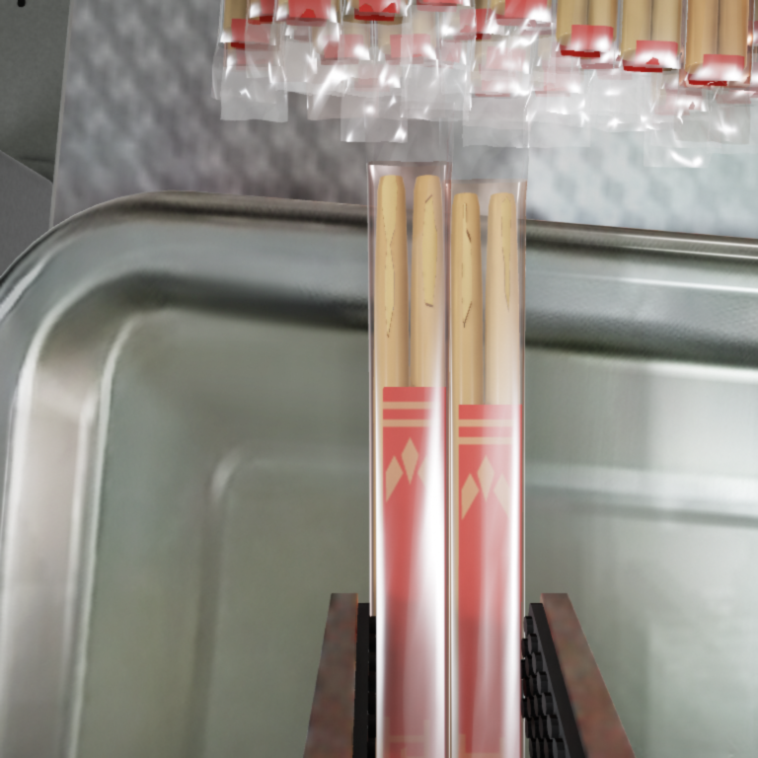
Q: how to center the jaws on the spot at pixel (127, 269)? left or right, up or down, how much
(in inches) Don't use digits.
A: three inches left / two inches up
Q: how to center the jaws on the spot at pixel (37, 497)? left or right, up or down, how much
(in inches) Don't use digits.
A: three inches left / zero inches up
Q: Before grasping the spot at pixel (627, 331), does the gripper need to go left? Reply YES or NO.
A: NO
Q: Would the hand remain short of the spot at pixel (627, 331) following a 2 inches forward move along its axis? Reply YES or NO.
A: YES
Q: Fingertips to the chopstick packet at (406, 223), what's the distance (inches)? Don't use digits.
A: three inches
